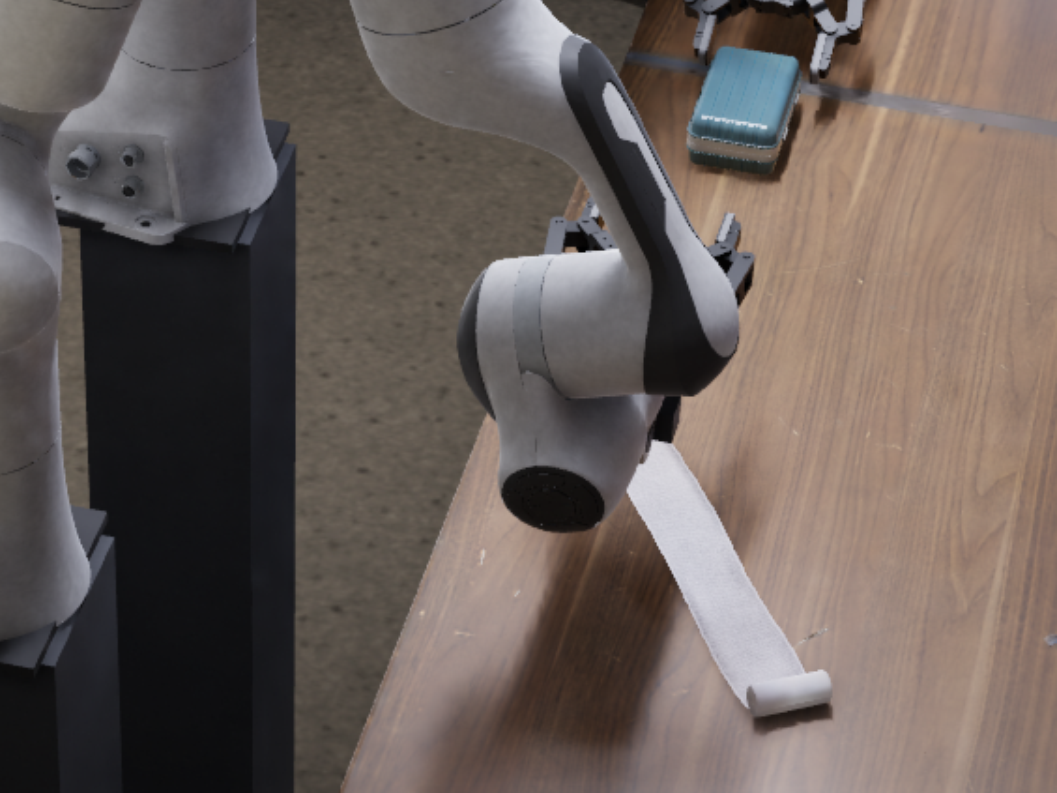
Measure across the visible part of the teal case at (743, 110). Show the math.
Physical size ≈ 7.8 cm
Edges: (697, 95), (789, 125)
Apparent size = √((789 - 697)² + (125 - 95)²) = 97 px
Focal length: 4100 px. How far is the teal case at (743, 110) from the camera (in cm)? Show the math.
Distance from the camera = focal length · physical size / apparent size = 4100 · 7.8 / 97 = 329.7 cm
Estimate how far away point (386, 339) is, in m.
4.515
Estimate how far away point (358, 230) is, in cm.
467.3
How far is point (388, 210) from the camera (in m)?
4.705
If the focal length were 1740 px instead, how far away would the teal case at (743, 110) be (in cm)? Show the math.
Distance from the camera = focal length · physical size / apparent size = 1740 · 7.8 / 97 = 139.9 cm
